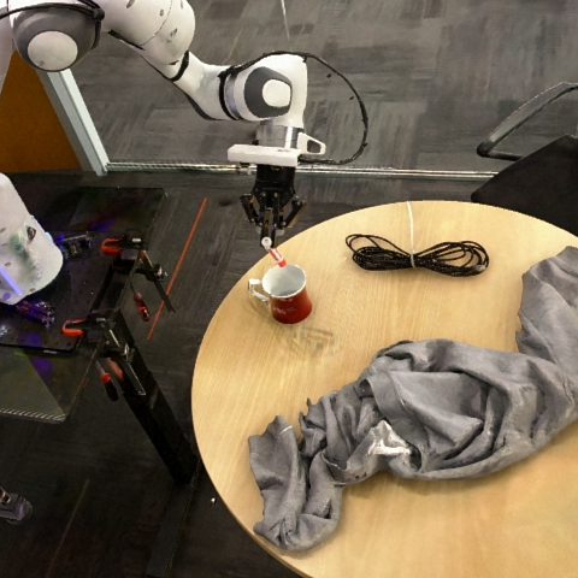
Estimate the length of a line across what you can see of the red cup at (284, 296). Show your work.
Real size ≈ 12.7 cm
Edge pixels: (270, 269), (298, 322)
Size in pixels = √((298 − 270)² + (322 − 269)²) = 60 px
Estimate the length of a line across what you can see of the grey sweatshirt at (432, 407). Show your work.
Real size ≈ 28.3 cm
Edge pixels: (396, 342), (471, 478)
Size in pixels = √((471 − 396)² + (478 − 342)²) = 155 px
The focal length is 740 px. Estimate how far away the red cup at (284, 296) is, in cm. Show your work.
Distance from the camera = focal length × real size ÷ size in pixels = 740 × 12.7 ÷ 60 = 156.6 cm
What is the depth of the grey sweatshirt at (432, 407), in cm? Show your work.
Distance from the camera = focal length × real size ÷ size in pixels = 740 × 28.3 ÷ 155 = 135.1 cm
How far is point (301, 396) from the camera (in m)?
1.461
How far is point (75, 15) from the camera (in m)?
1.024
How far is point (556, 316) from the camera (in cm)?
140.8
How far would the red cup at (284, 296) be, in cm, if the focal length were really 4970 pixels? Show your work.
Distance from the camera = focal length × real size ÷ size in pixels = 4970 × 12.7 ÷ 60 = 1052.0 cm
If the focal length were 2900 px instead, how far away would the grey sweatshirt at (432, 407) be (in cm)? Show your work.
Distance from the camera = focal length × real size ÷ size in pixels = 2900 × 28.3 ÷ 155 = 529.5 cm
